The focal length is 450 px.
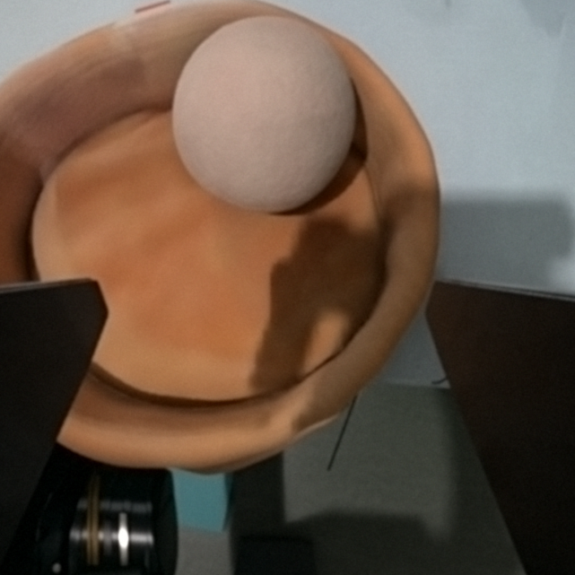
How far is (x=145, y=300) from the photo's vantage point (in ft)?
0.750

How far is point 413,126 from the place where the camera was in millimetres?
203

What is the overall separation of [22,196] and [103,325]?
0.576ft

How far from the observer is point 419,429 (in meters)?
1.002

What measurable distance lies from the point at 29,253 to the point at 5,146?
57 millimetres

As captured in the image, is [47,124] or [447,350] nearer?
[447,350]

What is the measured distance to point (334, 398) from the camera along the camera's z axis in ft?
0.608

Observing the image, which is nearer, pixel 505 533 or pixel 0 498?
pixel 0 498

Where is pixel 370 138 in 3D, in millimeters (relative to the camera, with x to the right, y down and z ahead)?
(44, -82, 233)

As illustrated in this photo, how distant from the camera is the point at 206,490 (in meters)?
0.957

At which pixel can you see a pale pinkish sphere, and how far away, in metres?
(294,91), 0.162 metres

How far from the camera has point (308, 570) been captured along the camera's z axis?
2.714ft

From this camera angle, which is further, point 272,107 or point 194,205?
point 194,205

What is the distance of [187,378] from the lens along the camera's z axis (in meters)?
0.225

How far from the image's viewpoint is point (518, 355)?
0.227ft

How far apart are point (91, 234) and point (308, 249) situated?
0.116m

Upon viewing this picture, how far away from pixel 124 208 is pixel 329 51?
135mm

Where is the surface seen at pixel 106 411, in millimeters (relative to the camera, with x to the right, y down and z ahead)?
(-78, 51, 198)
